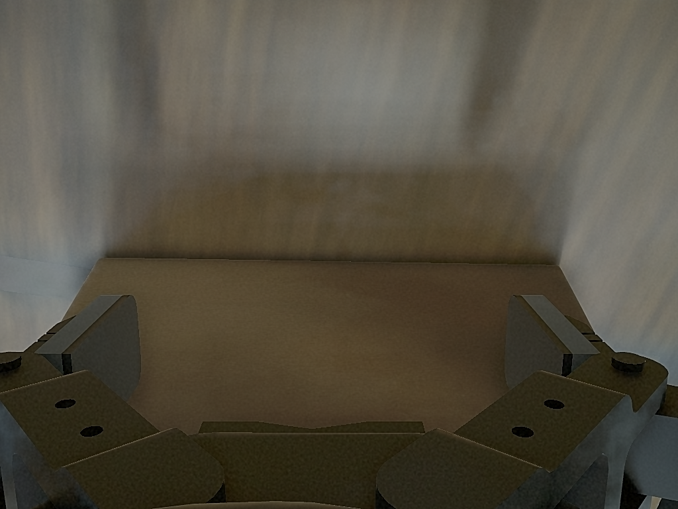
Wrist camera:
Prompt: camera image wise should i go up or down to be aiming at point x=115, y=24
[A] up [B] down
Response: [A] up

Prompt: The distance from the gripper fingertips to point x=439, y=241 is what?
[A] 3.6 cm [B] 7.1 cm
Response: [B] 7.1 cm

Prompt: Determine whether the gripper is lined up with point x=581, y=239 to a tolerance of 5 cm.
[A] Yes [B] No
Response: [B] No

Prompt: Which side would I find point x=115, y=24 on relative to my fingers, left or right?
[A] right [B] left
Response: [B] left

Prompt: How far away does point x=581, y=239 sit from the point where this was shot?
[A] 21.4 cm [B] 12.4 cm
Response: [A] 21.4 cm

